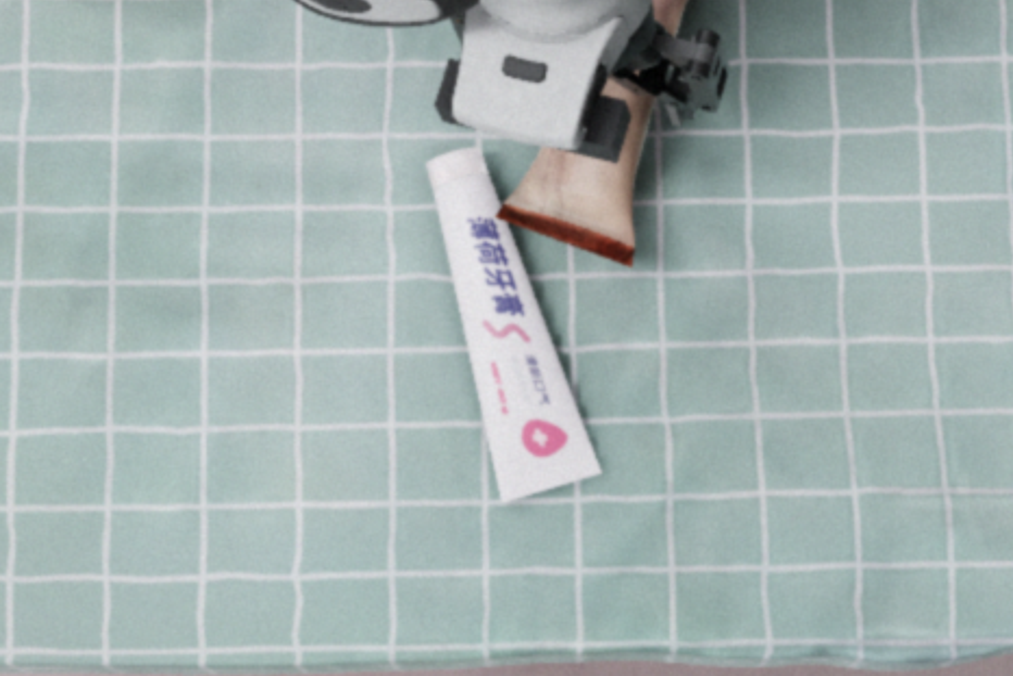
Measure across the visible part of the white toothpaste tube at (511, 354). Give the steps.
Actual size ≈ 17.0 cm
Edges: (459, 178), (552, 488)
Size in the image = sqrt((552 - 459)^2 + (488 - 178)^2) = 324 px
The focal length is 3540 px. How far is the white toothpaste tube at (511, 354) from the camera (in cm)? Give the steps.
Depth = focal length * actual size / size in the image = 3540 * 17.0 / 324 = 185.7 cm
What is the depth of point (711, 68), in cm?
179.4
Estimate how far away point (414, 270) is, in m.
1.884
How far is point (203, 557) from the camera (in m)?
1.835
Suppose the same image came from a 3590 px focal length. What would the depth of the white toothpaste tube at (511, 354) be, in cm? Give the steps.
Depth = focal length * actual size / size in the image = 3590 * 17.0 / 324 = 188.4 cm
